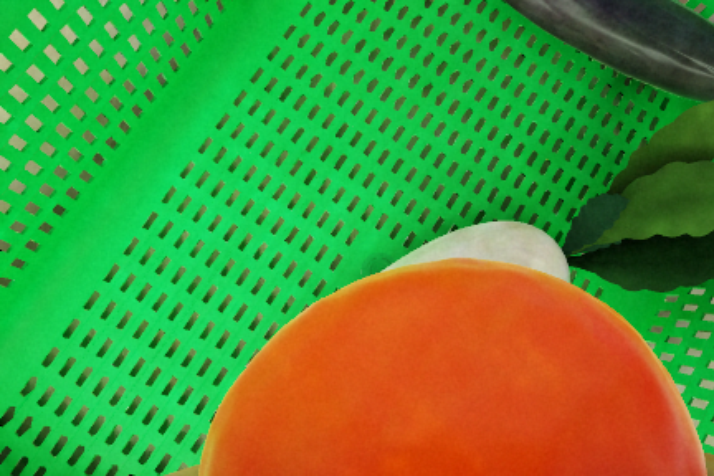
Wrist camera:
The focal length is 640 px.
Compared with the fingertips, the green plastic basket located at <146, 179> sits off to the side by 0.115 m left.
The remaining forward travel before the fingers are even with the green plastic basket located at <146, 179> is 0.155 m.
